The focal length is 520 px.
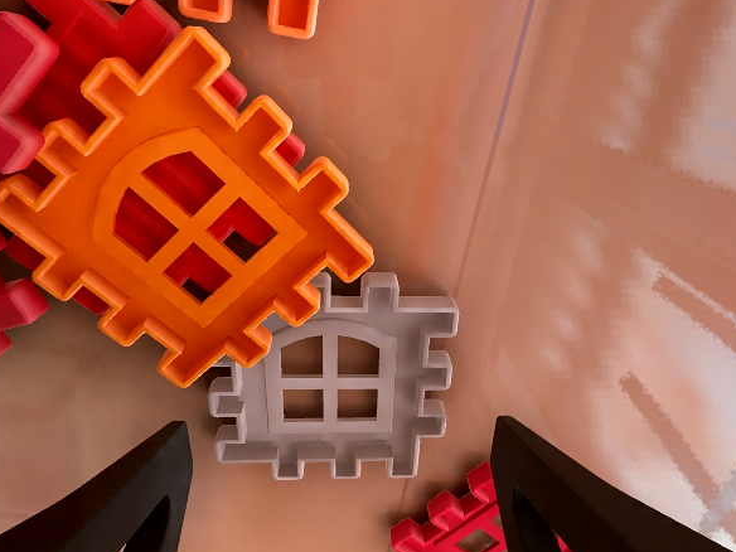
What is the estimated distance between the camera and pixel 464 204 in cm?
10.5

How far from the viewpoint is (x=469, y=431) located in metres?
0.131

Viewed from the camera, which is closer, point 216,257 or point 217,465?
point 216,257

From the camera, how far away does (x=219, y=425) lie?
126 mm

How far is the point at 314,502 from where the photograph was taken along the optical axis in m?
0.139

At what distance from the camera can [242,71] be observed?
92mm

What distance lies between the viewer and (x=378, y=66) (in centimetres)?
9.3

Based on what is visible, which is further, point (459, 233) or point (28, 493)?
point (28, 493)

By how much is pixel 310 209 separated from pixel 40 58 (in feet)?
0.152

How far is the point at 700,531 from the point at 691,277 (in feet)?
0.285

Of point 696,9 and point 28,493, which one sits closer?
point 696,9

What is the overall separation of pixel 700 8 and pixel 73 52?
0.351 ft

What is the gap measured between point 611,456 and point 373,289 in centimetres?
8.2

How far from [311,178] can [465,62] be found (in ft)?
0.115

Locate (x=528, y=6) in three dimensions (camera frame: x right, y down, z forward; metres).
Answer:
(0.028, -0.047, 0.090)

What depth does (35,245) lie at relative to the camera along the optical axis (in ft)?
0.299

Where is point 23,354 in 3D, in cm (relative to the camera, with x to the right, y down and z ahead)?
(-7.7, 1.8, 11.5)

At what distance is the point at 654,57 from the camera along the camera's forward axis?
9.4 centimetres

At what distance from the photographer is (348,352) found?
11.9cm

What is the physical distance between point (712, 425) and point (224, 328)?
12.5cm

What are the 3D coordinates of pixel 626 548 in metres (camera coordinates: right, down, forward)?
(0.032, 0.034, 0.064)
